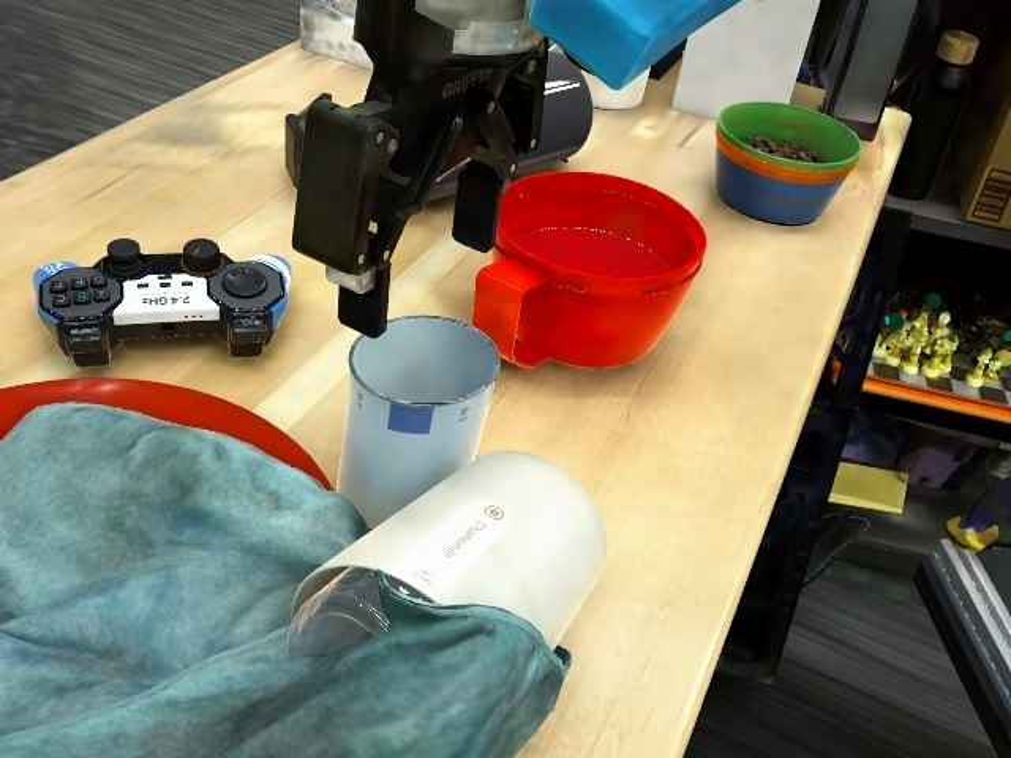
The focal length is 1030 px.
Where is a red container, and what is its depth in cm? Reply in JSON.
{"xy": [577, 266], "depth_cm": 68.2}
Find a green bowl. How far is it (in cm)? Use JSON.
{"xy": [833, 139], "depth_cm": 88.2}
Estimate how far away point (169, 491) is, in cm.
47.8
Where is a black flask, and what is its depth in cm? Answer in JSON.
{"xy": [945, 79], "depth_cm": 140.7}
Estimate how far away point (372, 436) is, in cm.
48.5
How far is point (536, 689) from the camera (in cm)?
38.3
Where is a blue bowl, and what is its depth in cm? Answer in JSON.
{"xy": [776, 206], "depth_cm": 83.6}
